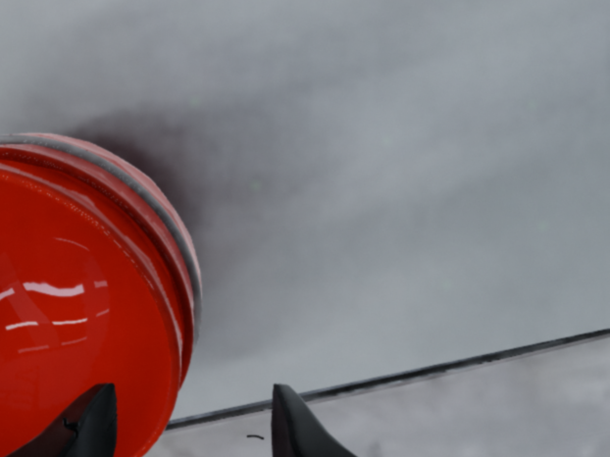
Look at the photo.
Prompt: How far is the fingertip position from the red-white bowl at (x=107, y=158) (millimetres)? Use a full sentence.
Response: From the fingertips, the distance to the red-white bowl at (x=107, y=158) comes to 88 mm.

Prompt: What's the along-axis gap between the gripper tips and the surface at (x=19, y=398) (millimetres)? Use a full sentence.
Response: Counting only the direction the gripper points, the surface at (x=19, y=398) is ahead of the jaw tips by 49 mm.

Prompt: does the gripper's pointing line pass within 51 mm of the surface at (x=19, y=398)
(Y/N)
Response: N

